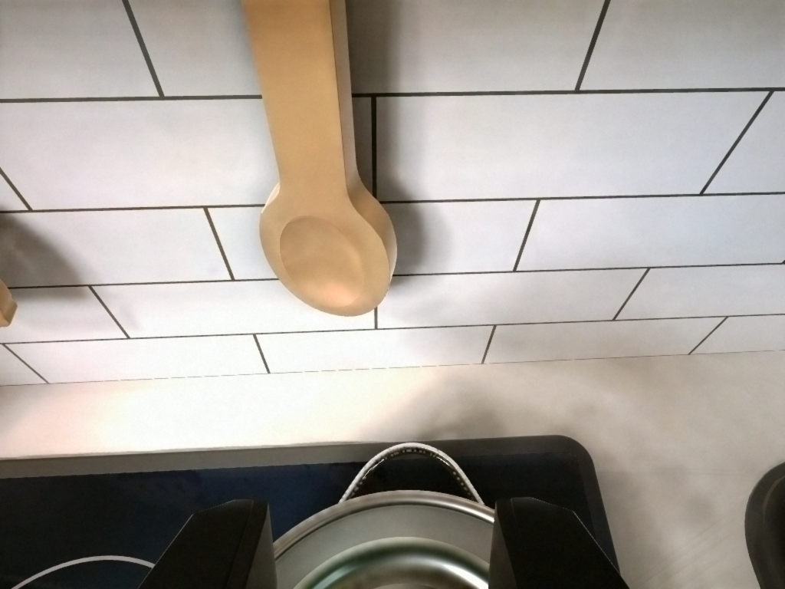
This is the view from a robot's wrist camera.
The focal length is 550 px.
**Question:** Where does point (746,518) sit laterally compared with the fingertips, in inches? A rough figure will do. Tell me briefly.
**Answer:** About 6 inches to the right, I think.

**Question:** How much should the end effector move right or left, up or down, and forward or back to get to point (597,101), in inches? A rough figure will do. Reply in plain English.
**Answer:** 2 inches to the right, 3 inches up and 3 inches forward in the hand's frame.

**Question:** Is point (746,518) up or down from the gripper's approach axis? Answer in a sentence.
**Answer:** In the gripper's frame, the vertical direction toward point (746,518) is down.

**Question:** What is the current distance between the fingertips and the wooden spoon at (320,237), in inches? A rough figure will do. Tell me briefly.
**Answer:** roughly 3 inches

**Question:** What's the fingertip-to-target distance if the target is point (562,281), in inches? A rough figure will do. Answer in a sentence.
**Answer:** I estimate 5 inches.

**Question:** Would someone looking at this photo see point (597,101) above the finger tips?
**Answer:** Yes.

